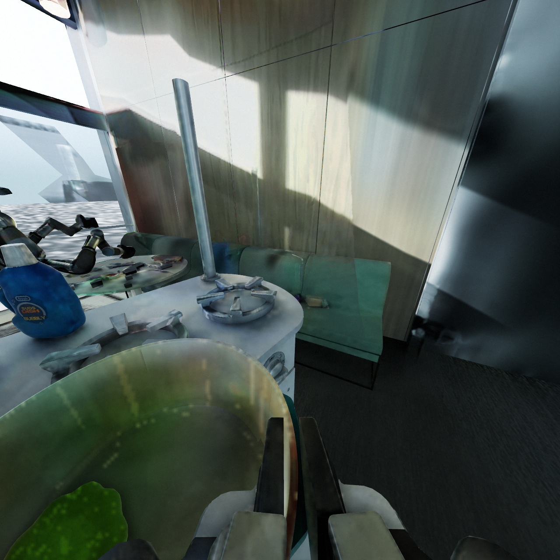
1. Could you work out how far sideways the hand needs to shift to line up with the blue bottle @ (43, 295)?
Around 0.30m left.
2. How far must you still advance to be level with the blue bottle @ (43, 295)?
Close to 0.16m.
